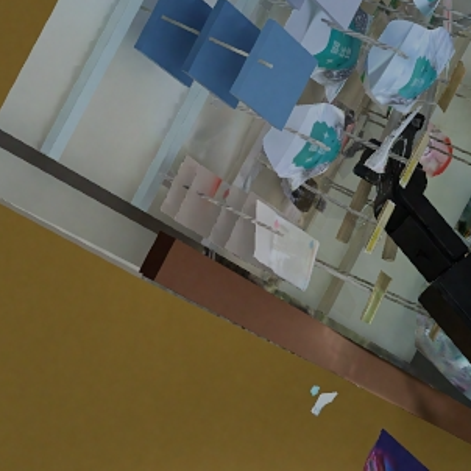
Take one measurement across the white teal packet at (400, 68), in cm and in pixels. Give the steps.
Physical size ≈ 12.6 cm
Edges: (378, 101), (427, 29)
Size in pixels = √((427 - 378)² + (101 - 29)²) = 87 px
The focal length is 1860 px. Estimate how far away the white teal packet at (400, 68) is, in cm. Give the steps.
Depth = focal length × physical size / size in pixels = 1860 × 12.6 / 87 = 269.4 cm
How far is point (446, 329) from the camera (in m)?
2.93
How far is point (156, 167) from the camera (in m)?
2.74
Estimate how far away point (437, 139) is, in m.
3.17
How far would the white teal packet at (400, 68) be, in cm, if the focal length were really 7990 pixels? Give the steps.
Depth = focal length × physical size / size in pixels = 7990 × 12.6 / 87 = 1157.2 cm
